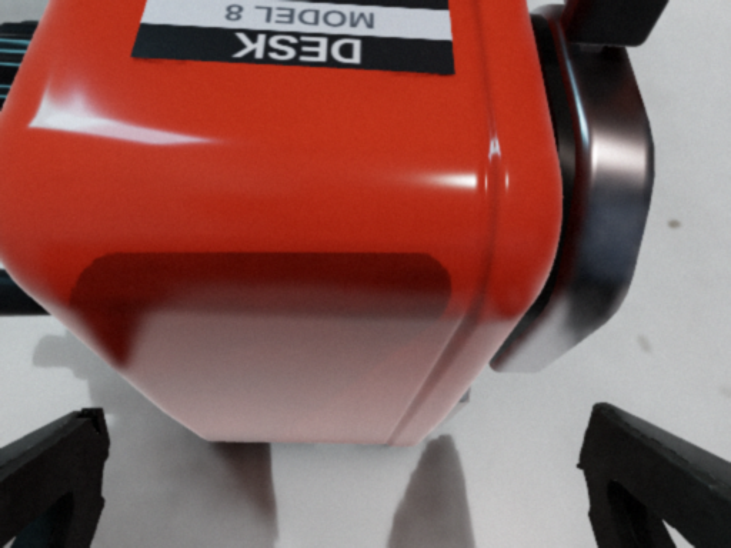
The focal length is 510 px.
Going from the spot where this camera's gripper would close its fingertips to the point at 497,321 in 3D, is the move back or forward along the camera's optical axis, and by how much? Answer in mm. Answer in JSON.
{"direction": "back", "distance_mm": 36}

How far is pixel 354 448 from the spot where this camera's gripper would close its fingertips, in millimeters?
57

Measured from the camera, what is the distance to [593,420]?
92 millimetres

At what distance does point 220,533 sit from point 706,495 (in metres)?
0.117

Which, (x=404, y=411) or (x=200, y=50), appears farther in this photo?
(x=404, y=411)

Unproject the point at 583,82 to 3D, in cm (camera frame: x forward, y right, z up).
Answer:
(6.3, 2.7, 2.4)

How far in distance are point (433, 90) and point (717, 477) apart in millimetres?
61

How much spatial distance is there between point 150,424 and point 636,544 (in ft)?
0.411

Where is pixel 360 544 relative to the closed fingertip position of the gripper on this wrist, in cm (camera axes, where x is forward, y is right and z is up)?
(4.2, 0.2, -4.3)

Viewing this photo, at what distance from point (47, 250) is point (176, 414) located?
0.068m

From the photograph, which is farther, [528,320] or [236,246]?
[528,320]

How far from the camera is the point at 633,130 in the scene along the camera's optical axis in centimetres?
6.0

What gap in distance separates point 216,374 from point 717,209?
0.658 feet

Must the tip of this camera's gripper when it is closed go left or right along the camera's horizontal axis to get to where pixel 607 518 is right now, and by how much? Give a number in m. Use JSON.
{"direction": "right", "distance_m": 0.045}

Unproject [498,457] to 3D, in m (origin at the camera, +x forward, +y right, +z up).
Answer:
(0.149, 0.039, -0.054)

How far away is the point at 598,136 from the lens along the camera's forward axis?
2.36 inches

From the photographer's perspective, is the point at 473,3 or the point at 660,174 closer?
the point at 473,3

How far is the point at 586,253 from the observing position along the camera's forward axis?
62 mm

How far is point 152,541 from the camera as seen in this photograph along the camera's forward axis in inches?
5.30

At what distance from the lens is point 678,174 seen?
201mm

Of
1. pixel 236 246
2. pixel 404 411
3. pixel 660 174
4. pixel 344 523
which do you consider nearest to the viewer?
pixel 236 246

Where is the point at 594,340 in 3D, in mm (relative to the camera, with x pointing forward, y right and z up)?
(168, 76, -22)

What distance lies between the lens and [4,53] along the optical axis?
0.214 feet

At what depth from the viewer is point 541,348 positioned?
0.259ft

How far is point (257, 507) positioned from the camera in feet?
0.458

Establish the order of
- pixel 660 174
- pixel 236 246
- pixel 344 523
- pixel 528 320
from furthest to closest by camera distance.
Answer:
pixel 660 174 > pixel 344 523 > pixel 528 320 > pixel 236 246

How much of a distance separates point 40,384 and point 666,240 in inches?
8.51
